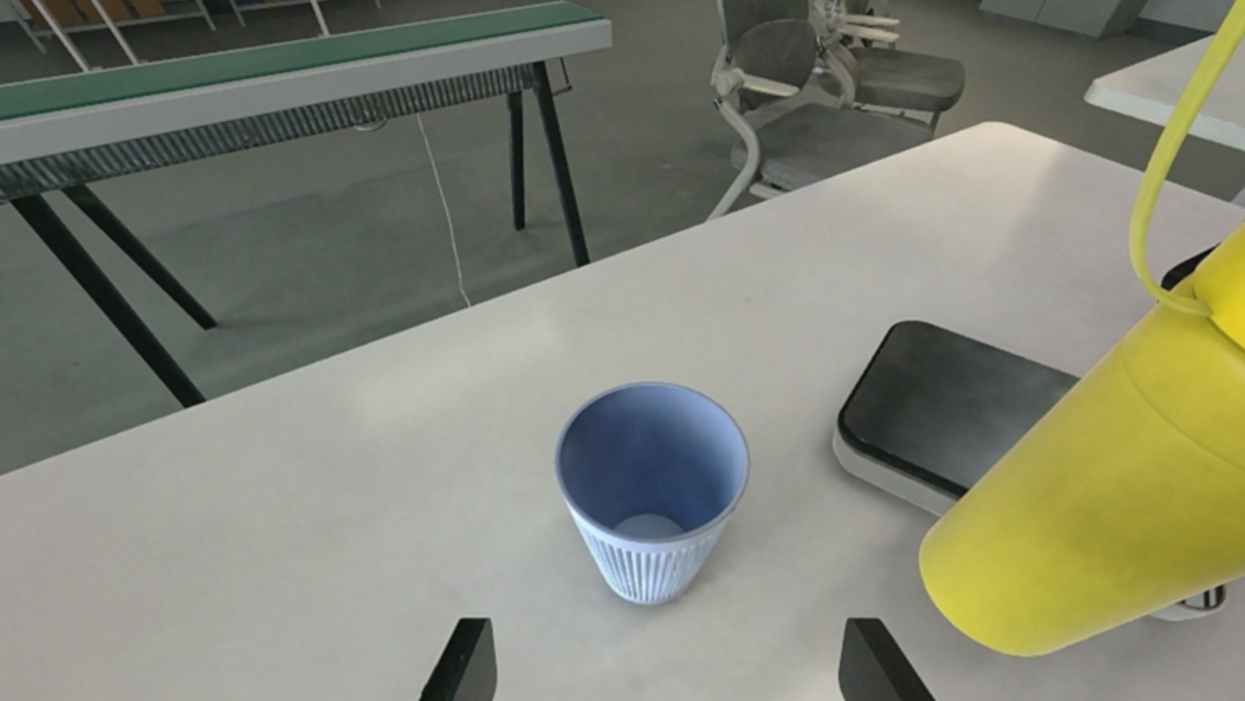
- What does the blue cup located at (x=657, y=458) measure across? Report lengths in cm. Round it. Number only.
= 8
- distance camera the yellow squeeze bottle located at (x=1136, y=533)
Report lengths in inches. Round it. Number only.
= 5
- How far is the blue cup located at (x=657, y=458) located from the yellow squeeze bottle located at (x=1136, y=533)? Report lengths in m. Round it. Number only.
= 0.18
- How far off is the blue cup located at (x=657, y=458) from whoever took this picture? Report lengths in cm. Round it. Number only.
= 27
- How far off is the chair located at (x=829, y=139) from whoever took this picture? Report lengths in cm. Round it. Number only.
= 135
